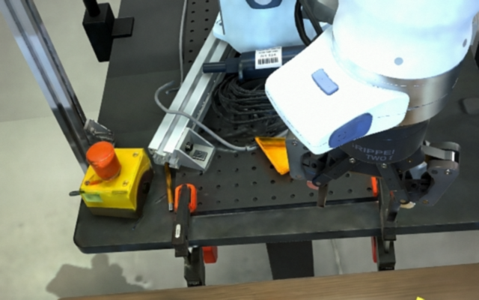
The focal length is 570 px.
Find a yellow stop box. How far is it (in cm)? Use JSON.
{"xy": [119, 189], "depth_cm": 76.0}
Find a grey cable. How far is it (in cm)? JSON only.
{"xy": [163, 107], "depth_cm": 81.8}
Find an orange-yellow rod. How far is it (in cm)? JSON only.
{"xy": [167, 170], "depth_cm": 83.5}
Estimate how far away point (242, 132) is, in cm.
85.4
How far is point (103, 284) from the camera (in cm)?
153.8
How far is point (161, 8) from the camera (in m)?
1.080
